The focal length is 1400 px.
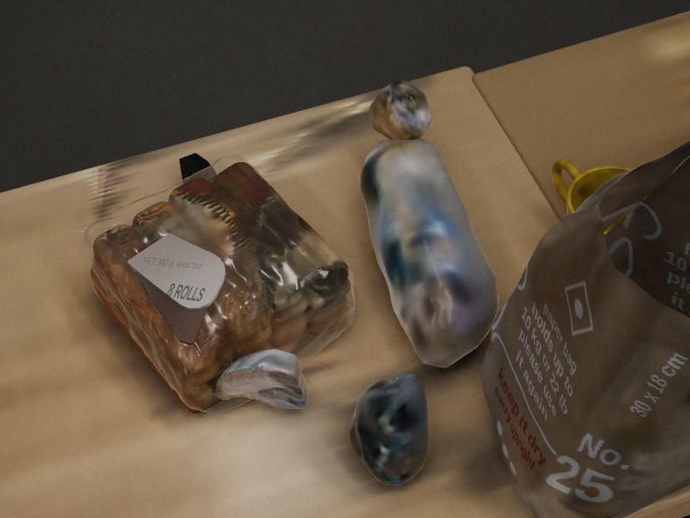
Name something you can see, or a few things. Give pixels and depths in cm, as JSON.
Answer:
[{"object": "glossy rounded cylinder", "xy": [426, 215], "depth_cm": 136.8}, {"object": "paper bag", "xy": [584, 370], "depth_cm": 108.2}, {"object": "brown bread", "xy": [275, 305], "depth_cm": 130.1}]

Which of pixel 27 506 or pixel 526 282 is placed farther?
pixel 27 506

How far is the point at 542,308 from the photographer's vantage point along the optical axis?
1.13m

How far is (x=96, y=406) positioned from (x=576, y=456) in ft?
1.55

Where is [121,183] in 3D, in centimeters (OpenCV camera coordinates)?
(-24.4, -8.2, 152.6)

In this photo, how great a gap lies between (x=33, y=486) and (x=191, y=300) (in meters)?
0.23

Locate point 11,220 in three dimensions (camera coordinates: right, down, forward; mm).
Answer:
(-358, -41, 1498)

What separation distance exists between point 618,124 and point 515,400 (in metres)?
0.45

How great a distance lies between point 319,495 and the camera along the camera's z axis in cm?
127.1

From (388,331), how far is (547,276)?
12.25 inches

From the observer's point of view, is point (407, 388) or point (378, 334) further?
point (378, 334)

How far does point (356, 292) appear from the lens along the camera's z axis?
1418mm

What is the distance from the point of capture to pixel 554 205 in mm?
1478

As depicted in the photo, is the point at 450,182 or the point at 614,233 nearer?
the point at 614,233

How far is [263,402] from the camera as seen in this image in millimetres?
1316

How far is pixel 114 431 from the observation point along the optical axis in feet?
4.34

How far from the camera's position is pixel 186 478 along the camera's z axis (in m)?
1.29

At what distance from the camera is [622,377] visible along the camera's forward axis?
105.6 centimetres
